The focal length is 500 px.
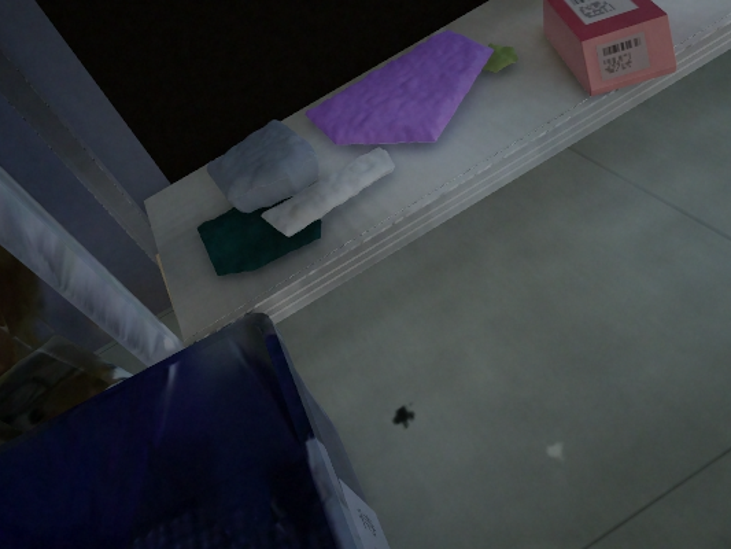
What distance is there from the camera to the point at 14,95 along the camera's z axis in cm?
70.8

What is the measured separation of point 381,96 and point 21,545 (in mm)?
812

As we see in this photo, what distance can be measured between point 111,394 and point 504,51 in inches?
30.37

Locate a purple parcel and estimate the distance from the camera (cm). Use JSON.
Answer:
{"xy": [424, 84], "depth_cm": 80.3}

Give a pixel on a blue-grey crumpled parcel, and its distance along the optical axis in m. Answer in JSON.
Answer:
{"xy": [288, 170], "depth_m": 0.682}

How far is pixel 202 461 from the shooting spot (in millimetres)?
731

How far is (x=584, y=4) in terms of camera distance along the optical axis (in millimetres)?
750

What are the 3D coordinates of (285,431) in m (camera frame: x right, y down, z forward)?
(-0.124, 0.243, 0.764)

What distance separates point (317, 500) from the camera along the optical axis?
72.1 cm

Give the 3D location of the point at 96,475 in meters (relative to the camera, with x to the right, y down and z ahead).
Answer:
(-0.368, 0.274, 0.662)

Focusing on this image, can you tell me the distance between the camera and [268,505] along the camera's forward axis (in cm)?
73.5

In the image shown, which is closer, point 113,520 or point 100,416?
point 100,416

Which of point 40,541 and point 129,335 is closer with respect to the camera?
point 129,335

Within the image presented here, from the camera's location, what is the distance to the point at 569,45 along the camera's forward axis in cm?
73.9

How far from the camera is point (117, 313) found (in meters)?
0.534

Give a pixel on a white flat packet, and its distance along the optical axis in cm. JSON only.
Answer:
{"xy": [307, 203], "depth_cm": 68.4}

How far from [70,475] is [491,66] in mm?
862

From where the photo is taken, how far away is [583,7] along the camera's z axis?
746mm

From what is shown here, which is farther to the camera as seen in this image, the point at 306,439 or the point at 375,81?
the point at 375,81

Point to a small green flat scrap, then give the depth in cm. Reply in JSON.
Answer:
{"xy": [494, 62], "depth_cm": 80.9}

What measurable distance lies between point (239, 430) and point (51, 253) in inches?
14.77
